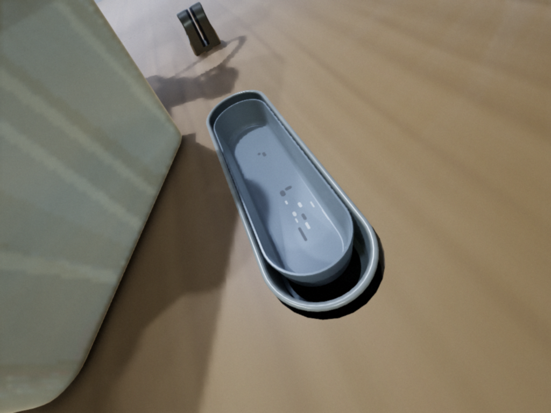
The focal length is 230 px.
Input: From the viewpoint of this shot, is the spot at pixel (x=16, y=340) under 20cm away?
Output: Yes
Input: So how far away from us is the grey oval tray at pixel (x=290, y=198) in this picture?
Output: The depth of the grey oval tray at pixel (x=290, y=198) is 18.2cm.
Input: Is it the case that the spot at pixel (x=136, y=139) lies farther from the camera than the grey clip at pixel (x=209, y=35)?
Output: No
Input: Say the depth of the spot at pixel (x=280, y=31).
Output: In this image, the depth of the spot at pixel (x=280, y=31) is roughly 30.2cm.
Input: Assess if the spot at pixel (x=65, y=386) is at a larger distance from the camera than the spot at pixel (x=459, y=49).
Output: No
Input: how far away is the spot at pixel (x=96, y=120) from the camera in this shot
Output: The distance from the camera to the spot at pixel (x=96, y=120) is 14.1cm.
Input: What depth does the camera see the spot at pixel (x=213, y=248) at?
Output: The z-distance from the camera to the spot at pixel (x=213, y=248) is 14.5cm.
